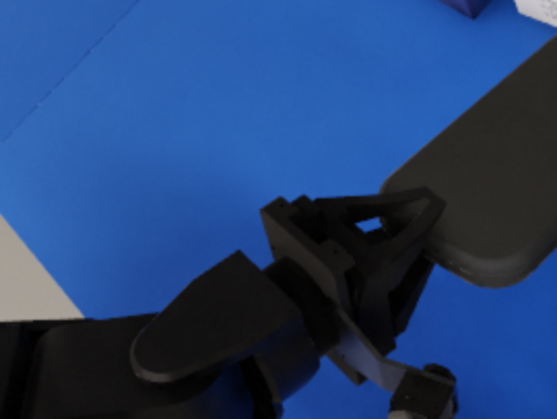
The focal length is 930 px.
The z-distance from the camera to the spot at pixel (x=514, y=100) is 56.5 cm.
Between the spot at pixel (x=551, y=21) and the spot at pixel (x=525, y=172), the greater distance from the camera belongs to the spot at pixel (x=551, y=21).
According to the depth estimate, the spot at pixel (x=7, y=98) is 94.3 cm from the camera.
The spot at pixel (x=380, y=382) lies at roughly 46.7 cm from the camera.
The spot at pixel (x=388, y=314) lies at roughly 49.2 cm from the camera.
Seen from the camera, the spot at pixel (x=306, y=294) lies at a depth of 47.3 cm.
